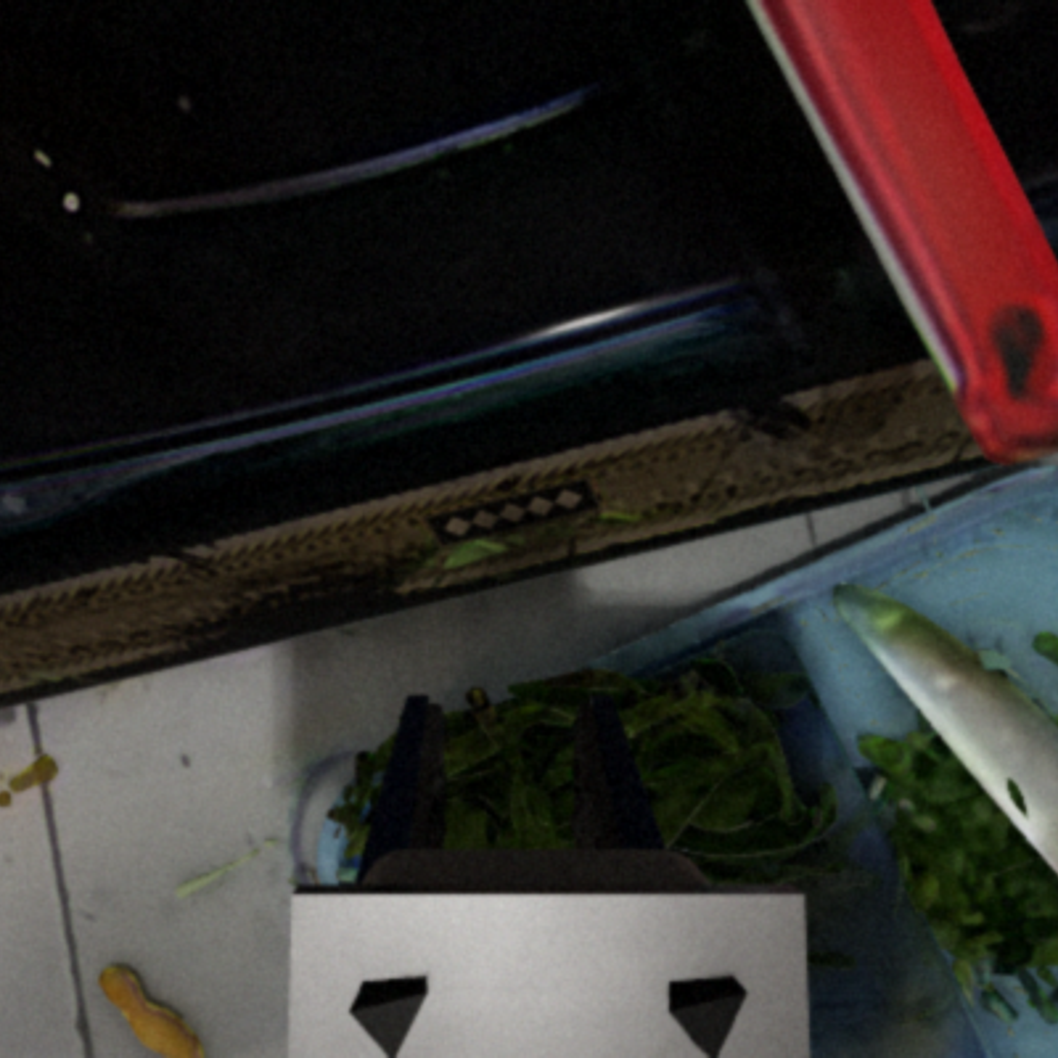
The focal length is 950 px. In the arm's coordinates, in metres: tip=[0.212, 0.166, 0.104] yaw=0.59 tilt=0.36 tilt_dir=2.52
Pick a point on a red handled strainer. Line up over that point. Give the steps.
Red handled strainer: pixel (1035, 363)
Spot straight below the gripper: (554, 678)
Gap right in the picture ≈ 0.085 m
Gap up in the picture ≈ 0.067 m
Picture right, in the arm's axes = (cos(yaw), sin(yaw)) = (cos(0.59), sin(0.59)) = (0.831, 0.556)
Picture up, in the arm's axes = (-sin(yaw), cos(yaw)) = (-0.556, 0.831)
Move = gap right × picture right + gap up × picture up = 0.085 × (0.831, 0.556) + 0.067 × (-0.556, 0.831) = (0.033, 0.103) m
Goal = tip + move = (0.212, 0.166) + (0.033, 0.103) = (0.245, 0.269) m
Distance to move = √(0.033² + 0.103²) = 0.108 m
Lined up before the move (within 0.02 m)? 0.108 ≥ 0.02, so no
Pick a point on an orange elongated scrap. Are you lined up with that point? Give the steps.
Orange elongated scrap: pixel (181, 1040)
Spot straight below the gripper: (554, 678)
Gap right in the picture ≈ -0.142 m
Gap up in the picture ≈ -0.143 m
Picture right, in the arm's axes = (cos(yaw), sin(yaw)) = (cos(0.59), sin(0.59)) = (0.831, 0.556)
Picture up, in the arm's axes = (-sin(yaw), cos(yaw)) = (-0.556, 0.831)
Move = gap right × picture right + gap up × picture up = -0.142 × (0.831, 0.556) + (-0.143) × (-0.556, 0.831) = (-0.038, -0.198) m
Goal = tip + move = (0.212, 0.166) + (-0.038, -0.198) = (0.174, -0.032) m
Distance to move = √((-0.038)² + (-0.198)²) = 0.202 m
Lined up (within 0.02 m)? 0.202 ≥ 0.02, so no
